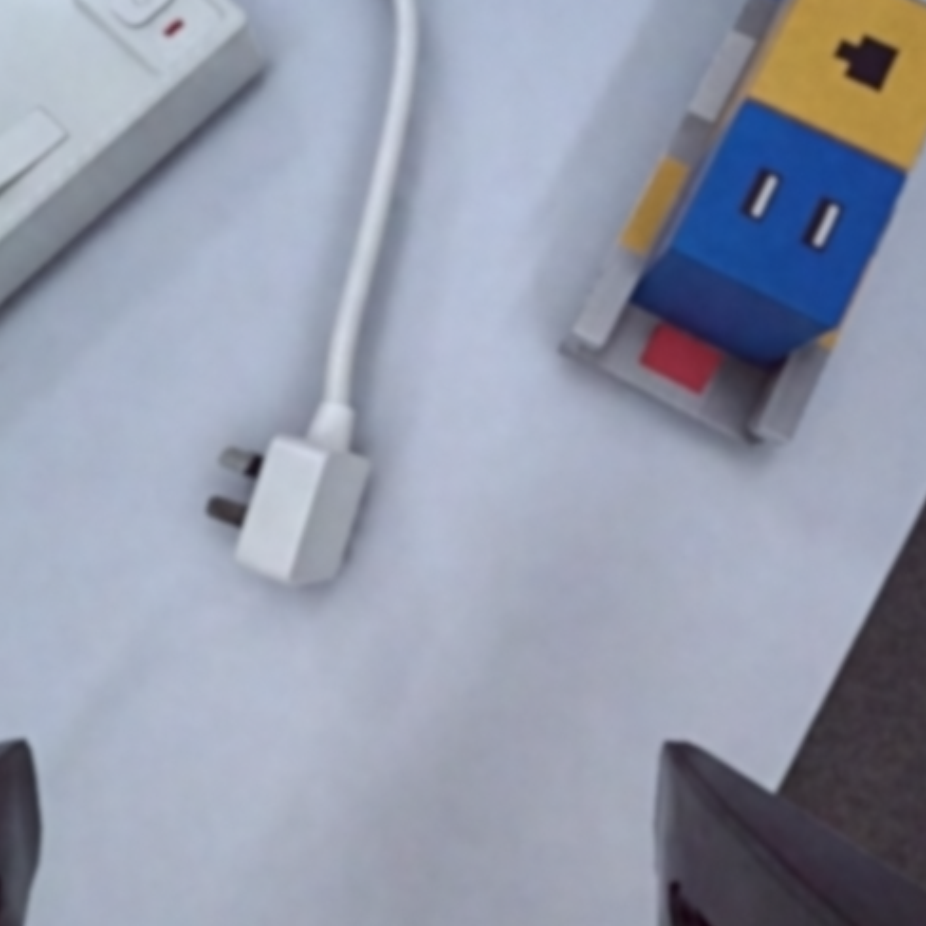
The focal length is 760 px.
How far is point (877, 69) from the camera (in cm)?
19.2
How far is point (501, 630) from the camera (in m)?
0.216
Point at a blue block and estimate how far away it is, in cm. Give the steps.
Pixel: (784, 222)
Endpoints: (715, 347), (822, 134)
Span in pixels = sqrt((822 - 715)**2 + (347 - 134)**2) = 238 px
Actual span ~ 6.1 cm
Depth = focal length * actual span / span in pixels = 760 * 6.1 / 238 = 19.5 cm
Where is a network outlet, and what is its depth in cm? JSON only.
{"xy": [858, 52], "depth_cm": 19.3}
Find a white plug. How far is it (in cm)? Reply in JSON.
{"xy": [302, 541], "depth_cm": 18.6}
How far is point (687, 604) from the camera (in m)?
0.217
